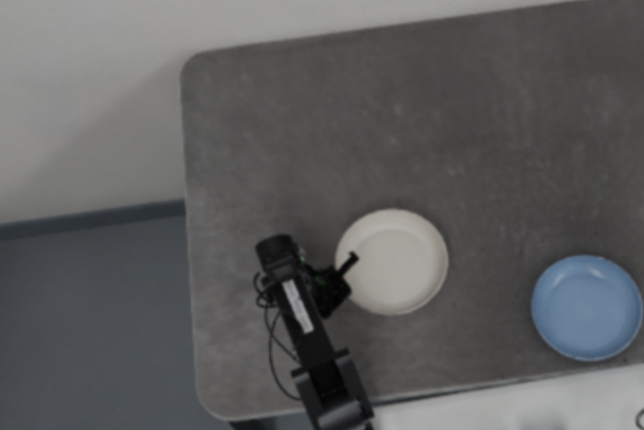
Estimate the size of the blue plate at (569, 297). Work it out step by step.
Physical size ≈ 19.8 cm
Edges: (531, 308), (642, 308)
Size in pixels = 642 - 531 = 111 px
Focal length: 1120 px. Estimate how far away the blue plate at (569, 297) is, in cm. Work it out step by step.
Distance = focal length · physical size / size in pixels = 1120 · 19.8 / 111 = 199.8 cm
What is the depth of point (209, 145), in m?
2.16
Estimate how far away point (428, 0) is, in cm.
222.7
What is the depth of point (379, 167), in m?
2.14
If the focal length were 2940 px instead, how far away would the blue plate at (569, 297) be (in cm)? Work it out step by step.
Distance = focal length · physical size / size in pixels = 2940 · 19.8 / 111 = 524.4 cm
